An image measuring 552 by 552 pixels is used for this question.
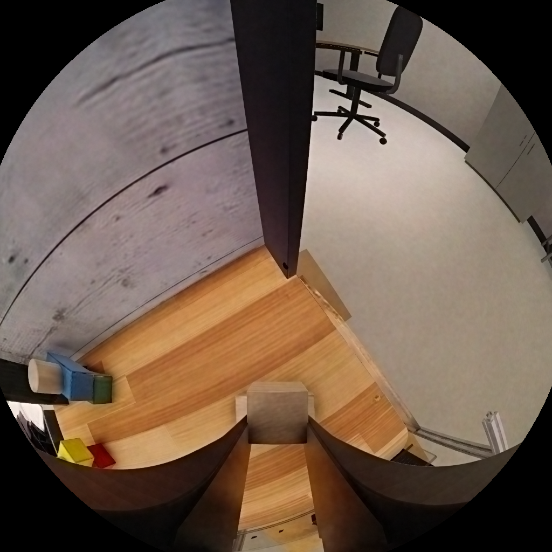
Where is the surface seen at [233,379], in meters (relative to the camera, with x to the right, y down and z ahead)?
(-0.035, 0.085, 0.152)

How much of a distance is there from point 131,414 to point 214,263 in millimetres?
179

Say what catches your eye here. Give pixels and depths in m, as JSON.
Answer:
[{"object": "blue block", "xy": [84, 381], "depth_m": 0.108}, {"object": "wooden cube", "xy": [266, 416], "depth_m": 0.080}, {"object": "green arch block", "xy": [103, 390], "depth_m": 0.130}]

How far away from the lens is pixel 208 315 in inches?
6.92

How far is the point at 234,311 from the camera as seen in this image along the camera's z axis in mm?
177

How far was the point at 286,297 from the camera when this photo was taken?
18.0cm

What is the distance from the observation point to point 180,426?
5.24 inches

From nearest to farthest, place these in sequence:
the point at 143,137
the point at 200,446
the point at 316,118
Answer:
the point at 143,137 < the point at 200,446 < the point at 316,118

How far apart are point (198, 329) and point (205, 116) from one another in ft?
0.532

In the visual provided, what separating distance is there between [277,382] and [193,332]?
97 mm

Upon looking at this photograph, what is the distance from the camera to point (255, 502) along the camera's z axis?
10.0cm

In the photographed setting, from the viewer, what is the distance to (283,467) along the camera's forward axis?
11.8 cm

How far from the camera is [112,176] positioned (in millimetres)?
70

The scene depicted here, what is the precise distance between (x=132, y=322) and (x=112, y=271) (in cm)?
8.5

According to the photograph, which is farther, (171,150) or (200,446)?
(200,446)

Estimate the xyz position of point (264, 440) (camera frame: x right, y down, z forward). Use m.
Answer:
(-0.005, 0.078, 0.075)

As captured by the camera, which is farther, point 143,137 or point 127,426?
point 127,426

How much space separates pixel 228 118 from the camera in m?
0.082
